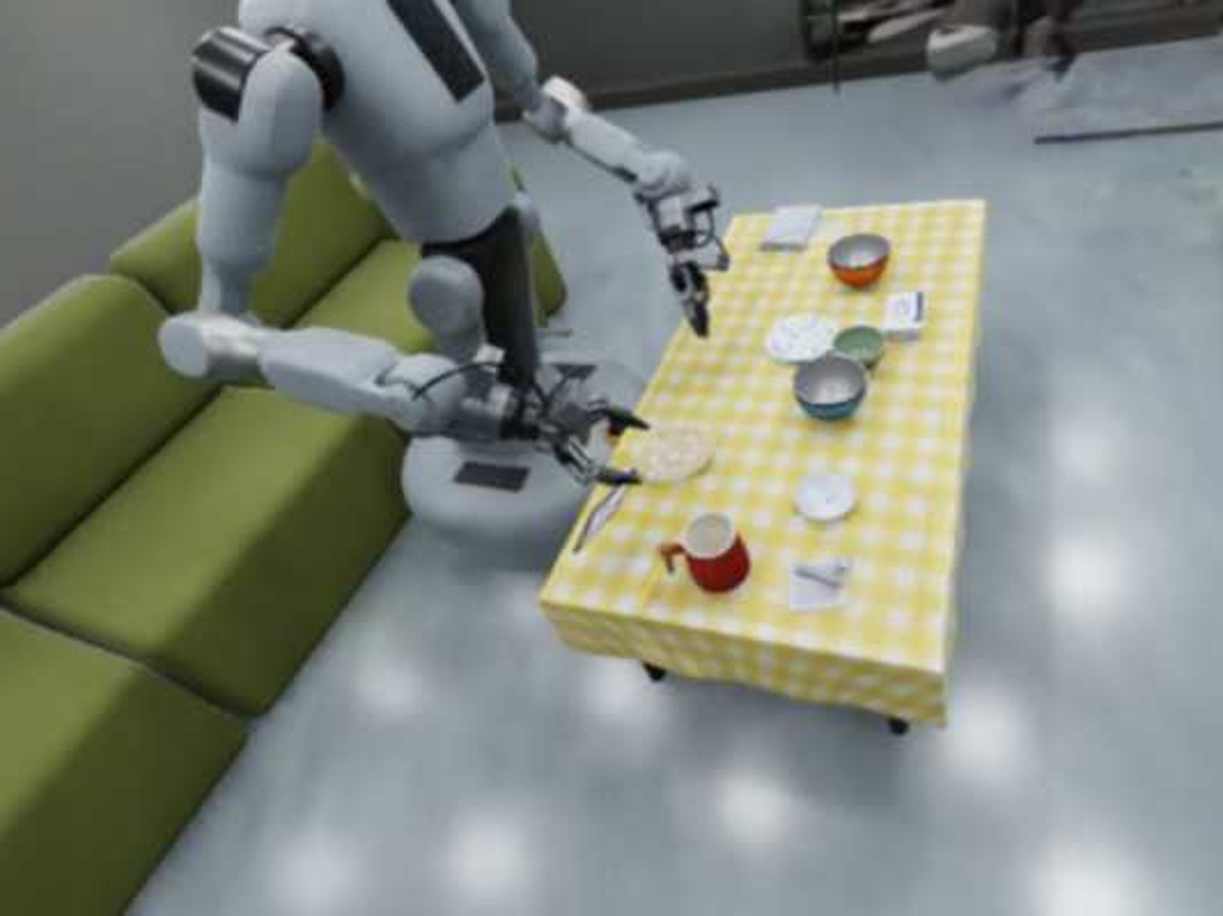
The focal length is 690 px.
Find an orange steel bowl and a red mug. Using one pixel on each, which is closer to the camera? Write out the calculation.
Orange steel bowl: at (850, 262), depth ~ 143.7 cm
Red mug: at (728, 554), depth ~ 94.1 cm
Depths: 94.1 < 143.7
Answer: red mug
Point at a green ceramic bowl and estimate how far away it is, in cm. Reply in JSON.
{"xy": [870, 343], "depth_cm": 124.8}
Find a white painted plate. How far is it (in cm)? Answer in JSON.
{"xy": [783, 340], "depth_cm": 134.2}
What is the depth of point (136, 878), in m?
1.273
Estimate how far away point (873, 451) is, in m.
1.103
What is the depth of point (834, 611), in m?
0.928
